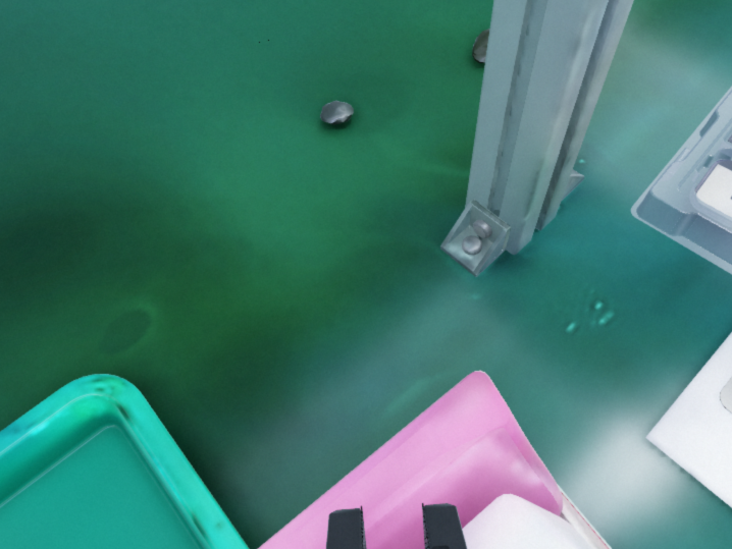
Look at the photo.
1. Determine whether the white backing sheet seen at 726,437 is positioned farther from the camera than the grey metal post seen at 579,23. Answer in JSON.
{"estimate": true}
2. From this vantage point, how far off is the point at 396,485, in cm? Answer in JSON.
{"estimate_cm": 20.1}
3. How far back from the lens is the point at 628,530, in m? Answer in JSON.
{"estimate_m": 0.311}
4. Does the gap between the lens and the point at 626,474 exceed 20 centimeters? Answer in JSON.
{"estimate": true}
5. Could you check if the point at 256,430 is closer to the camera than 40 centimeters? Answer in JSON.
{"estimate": true}
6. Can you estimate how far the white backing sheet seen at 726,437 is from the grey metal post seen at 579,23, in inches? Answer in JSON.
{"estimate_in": 8.9}
